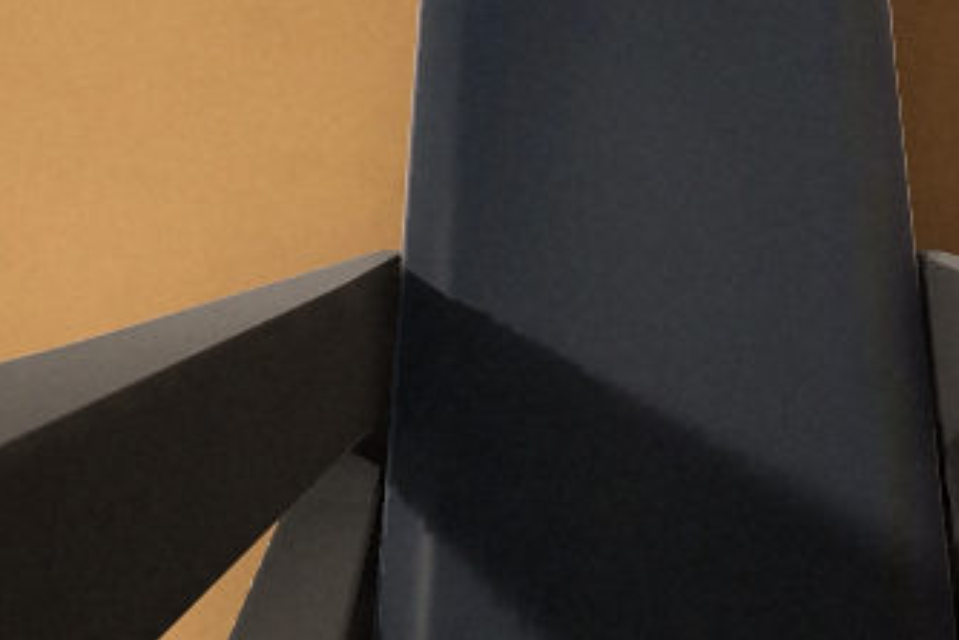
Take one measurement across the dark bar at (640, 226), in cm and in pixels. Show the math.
Real size ≈ 3.5 cm
Endpoints: (402, 226), (913, 226)
Size in the image = 913 - 402 = 511 px
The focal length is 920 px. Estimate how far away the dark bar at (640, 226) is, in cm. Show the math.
Depth = focal length × real size / size in the image = 920 × 3.5 / 511 = 6.3 cm
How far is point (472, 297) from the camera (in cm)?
6.0
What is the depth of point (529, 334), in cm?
6.0
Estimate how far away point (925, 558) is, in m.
0.056
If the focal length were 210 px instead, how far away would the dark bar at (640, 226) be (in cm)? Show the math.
Depth = focal length × real size / size in the image = 210 × 3.5 / 511 = 1.4 cm
